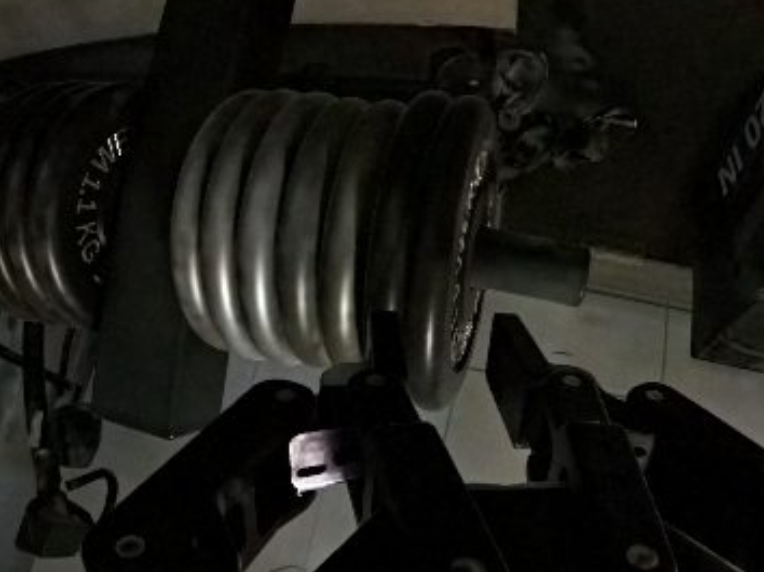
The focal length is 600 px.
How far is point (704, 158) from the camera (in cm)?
135.9
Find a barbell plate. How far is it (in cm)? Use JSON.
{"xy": [221, 236], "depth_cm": 21.3}
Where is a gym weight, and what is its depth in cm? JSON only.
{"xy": [428, 339], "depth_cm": 19.5}
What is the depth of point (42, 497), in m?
1.256
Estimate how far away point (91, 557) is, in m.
0.078
